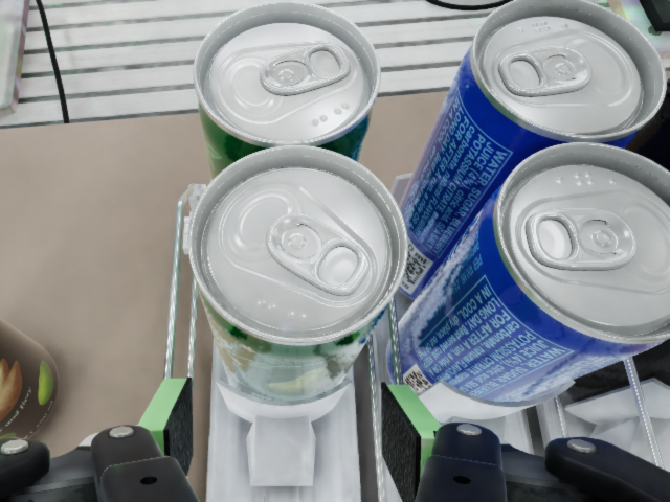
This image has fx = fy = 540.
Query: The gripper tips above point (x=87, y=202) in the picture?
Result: no
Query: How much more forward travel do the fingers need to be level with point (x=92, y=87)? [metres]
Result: 0.362m
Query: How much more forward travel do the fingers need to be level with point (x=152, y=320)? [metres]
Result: 0.113m
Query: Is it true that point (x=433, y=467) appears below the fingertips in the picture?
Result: yes
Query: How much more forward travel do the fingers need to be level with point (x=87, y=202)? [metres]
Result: 0.145m
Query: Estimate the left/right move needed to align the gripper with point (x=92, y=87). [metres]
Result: 0.169m to the left
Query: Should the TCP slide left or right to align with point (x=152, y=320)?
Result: left
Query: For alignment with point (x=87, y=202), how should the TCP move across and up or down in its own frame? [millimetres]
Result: 104mm to the left / 64mm up
